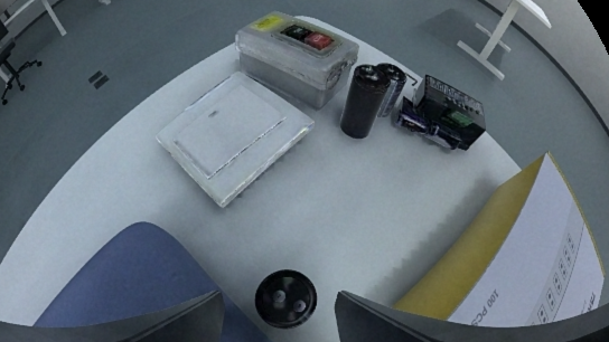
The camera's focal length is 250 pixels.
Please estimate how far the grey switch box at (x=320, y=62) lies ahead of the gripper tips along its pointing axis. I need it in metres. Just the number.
0.139
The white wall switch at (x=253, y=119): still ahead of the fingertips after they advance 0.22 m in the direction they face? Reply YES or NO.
NO
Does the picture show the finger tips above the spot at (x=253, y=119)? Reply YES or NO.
NO
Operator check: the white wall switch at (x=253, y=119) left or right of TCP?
left
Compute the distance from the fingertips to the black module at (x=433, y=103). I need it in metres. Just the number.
0.202
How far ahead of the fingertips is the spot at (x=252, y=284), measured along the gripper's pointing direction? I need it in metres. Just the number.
0.047
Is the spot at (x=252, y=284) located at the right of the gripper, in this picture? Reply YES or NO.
NO
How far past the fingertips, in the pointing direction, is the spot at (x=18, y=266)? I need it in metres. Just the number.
0.038
